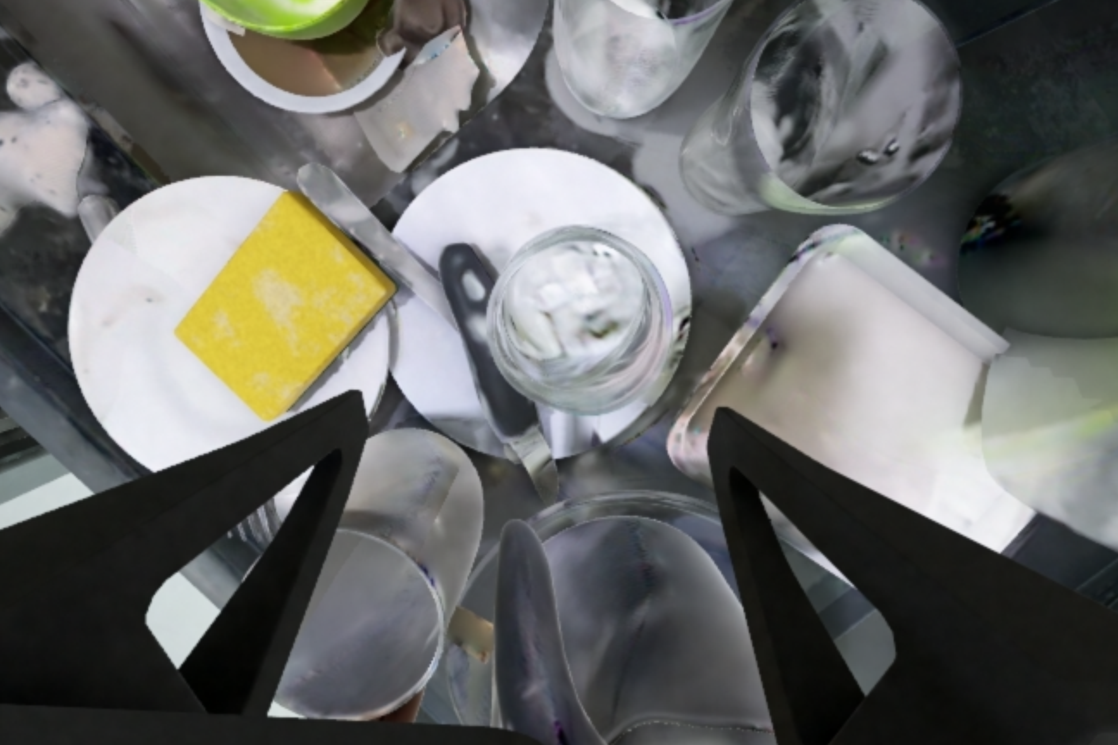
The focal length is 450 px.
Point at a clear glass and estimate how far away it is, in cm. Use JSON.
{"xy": [551, 292], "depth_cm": 27.1}
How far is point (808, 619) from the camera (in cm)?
8.7
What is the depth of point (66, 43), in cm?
31.1
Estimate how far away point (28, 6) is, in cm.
30.6
